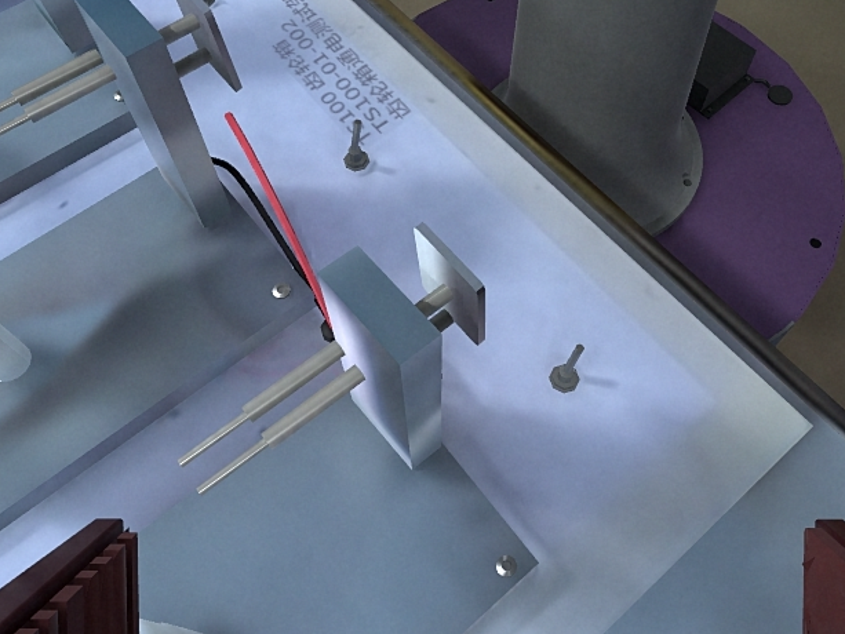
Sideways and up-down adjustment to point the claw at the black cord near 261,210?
Left by 61 mm, up by 55 mm.
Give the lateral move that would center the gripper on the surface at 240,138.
Left by 57 mm.
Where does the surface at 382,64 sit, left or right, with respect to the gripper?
Left.
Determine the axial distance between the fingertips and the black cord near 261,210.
133 mm.
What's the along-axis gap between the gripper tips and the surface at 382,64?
183 mm.
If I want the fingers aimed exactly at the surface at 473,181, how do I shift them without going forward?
Right by 3 mm, up by 65 mm.
